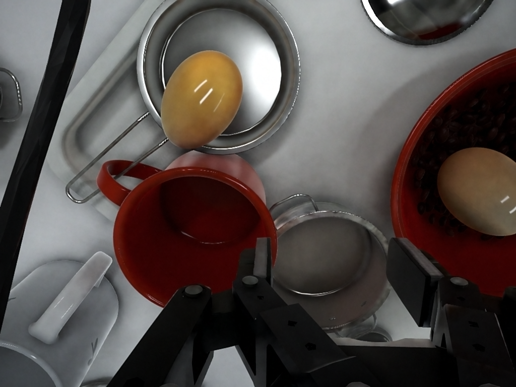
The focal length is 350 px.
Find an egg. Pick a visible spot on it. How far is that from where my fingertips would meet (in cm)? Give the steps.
Where the fingertips would meet: at (327, 253), depth ≈ 16.9 cm
Egg: at (488, 187), depth ≈ 19.5 cm
Ahead = object depth - fingertip depth = 19.5 - 16.9 = 2.6 cm
Right of the fingertips ≈ 9.4 cm
Down from the fingertips ≈ -3.2 cm
Straight-line distance = √(ahead² + right² + down²) = √(2.6² + 9.4² + (-3.2)²) = 10.3 cm
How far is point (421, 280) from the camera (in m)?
0.13
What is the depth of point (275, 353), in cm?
9.6
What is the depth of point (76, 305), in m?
0.22
